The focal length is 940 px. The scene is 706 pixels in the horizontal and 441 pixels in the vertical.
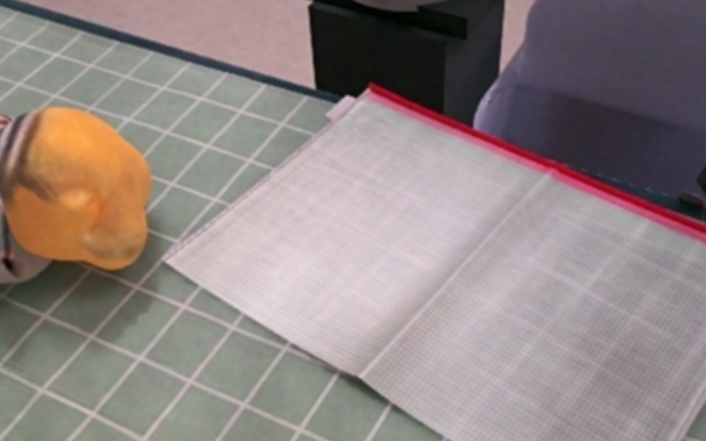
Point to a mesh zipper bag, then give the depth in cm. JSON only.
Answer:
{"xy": [490, 310], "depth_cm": 59.8}

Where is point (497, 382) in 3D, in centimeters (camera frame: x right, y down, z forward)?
(8.6, 9.7, 55.8)

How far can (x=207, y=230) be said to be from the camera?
66.4cm

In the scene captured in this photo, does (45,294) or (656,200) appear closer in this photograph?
(45,294)

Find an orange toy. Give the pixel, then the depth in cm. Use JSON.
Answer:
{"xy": [90, 177], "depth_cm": 56.9}

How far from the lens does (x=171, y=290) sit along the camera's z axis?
627 mm

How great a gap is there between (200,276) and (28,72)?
1.002ft

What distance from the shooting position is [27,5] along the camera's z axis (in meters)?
0.898

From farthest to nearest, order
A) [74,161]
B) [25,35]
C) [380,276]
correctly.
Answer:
[25,35] → [380,276] → [74,161]

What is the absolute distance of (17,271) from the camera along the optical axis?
589 mm

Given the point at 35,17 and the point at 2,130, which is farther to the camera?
the point at 35,17

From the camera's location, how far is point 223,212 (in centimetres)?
67.5

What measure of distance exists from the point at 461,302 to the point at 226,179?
0.688 feet

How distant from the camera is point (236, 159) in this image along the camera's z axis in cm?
71.9

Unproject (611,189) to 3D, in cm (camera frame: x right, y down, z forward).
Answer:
(18.4, -2.2, 67.1)

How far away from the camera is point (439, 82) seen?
857mm

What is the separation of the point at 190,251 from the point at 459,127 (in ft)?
0.757

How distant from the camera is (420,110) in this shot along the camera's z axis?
747 mm

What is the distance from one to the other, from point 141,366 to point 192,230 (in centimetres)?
12.1
